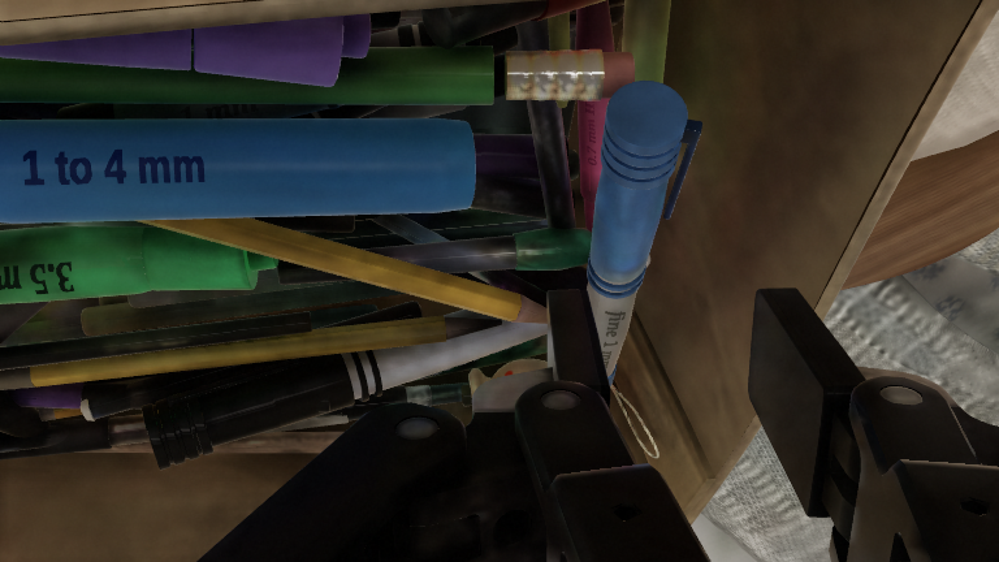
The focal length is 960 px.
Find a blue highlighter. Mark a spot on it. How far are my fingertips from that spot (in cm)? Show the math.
Where the fingertips would meet: pixel (667, 340), depth ≈ 17.0 cm
Blue highlighter: pixel (173, 181), depth ≈ 16.1 cm
Ahead = object depth - fingertip depth = 16.1 - 17.0 = -0.9 cm
Right of the fingertips ≈ -8.4 cm
Down from the fingertips ≈ -2.7 cm
Total distance = sqrt(ahead^2 + right^2 + down^2) = sqrt((-0.9)^2 + (-8.4)^2 + (-2.7)^2) = 8.9 cm
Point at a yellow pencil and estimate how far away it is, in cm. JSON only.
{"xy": [407, 275], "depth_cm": 22.3}
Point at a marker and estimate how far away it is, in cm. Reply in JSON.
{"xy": [632, 129], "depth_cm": 15.8}
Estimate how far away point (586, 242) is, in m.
0.24
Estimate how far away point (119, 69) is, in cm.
16.0
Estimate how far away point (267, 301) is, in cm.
28.5
